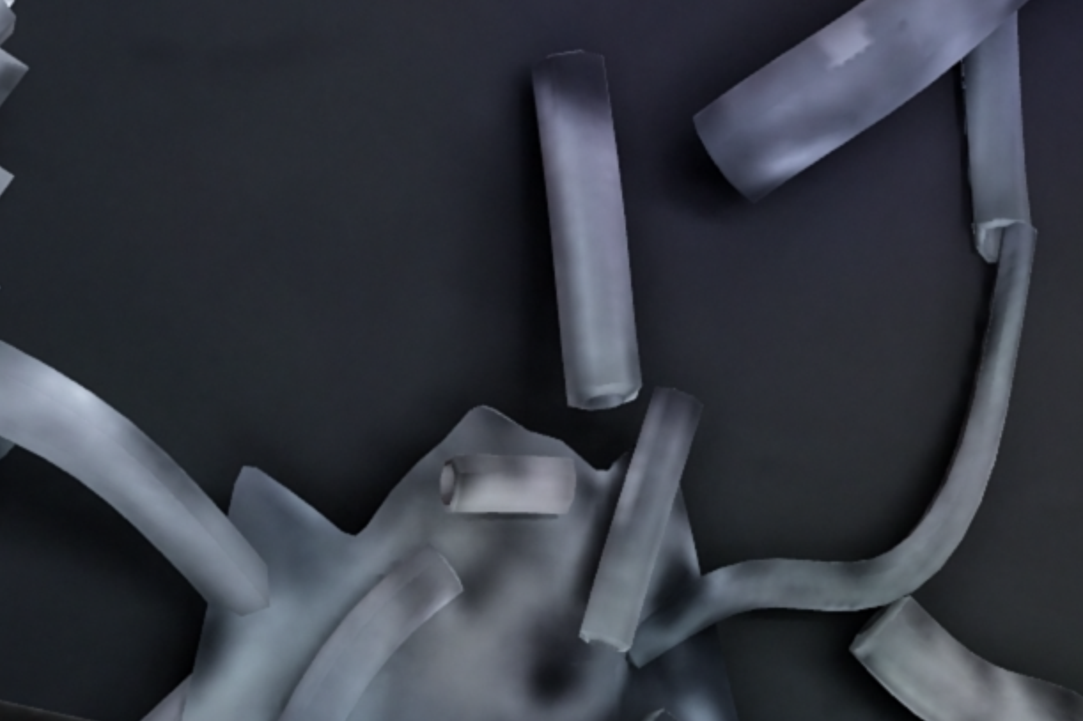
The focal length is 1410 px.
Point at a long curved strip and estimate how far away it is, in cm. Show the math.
Position in the image: (802, 110)
Edges: (855, 7), (914, 93)
Size in pixels = √((914 - 855)² + (93 - 7)²) = 104 px
Real size ≈ 1.2 cm
Distance = focal length × real size / size in pixels = 1410 × 1.2 / 104 = 16.3 cm
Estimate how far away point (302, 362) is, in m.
0.17
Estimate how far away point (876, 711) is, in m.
0.17
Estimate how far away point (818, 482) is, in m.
0.17
